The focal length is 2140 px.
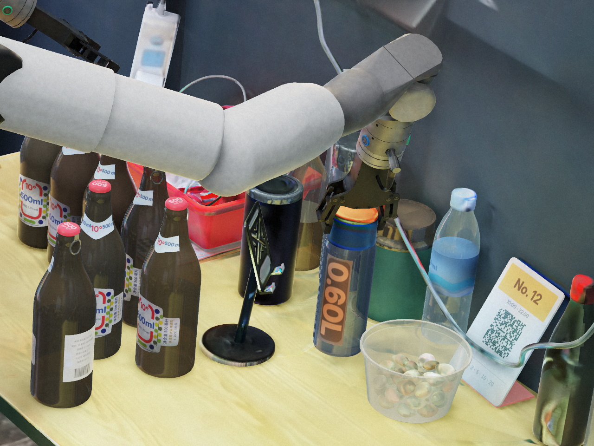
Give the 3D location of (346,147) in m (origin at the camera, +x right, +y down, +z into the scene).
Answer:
(0.066, -0.100, 2.834)

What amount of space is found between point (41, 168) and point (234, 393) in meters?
0.450

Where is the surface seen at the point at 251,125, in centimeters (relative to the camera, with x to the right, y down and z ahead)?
(-4.7, -10.2, 221.9)

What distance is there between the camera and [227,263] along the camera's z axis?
2968 mm

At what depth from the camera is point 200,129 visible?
2192 millimetres

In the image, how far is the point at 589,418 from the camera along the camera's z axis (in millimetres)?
2573

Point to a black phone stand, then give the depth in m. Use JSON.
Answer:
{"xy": [222, 347], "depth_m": 2.751}

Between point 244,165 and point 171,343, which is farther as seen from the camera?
point 171,343

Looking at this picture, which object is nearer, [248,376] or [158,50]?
[248,376]

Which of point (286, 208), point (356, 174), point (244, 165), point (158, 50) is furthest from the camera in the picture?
point (158, 50)

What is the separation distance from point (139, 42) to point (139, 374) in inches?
25.03

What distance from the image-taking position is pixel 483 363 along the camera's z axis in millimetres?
2729

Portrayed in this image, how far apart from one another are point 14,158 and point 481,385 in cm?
86.6

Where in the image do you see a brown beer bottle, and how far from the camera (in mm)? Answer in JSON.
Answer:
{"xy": [70, 372], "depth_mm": 2577}

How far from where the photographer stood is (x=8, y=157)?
3199 millimetres

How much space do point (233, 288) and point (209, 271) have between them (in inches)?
2.18

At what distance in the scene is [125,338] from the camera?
2.764m

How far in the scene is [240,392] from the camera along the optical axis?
267.5 centimetres

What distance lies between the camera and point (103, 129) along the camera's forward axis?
7.071ft
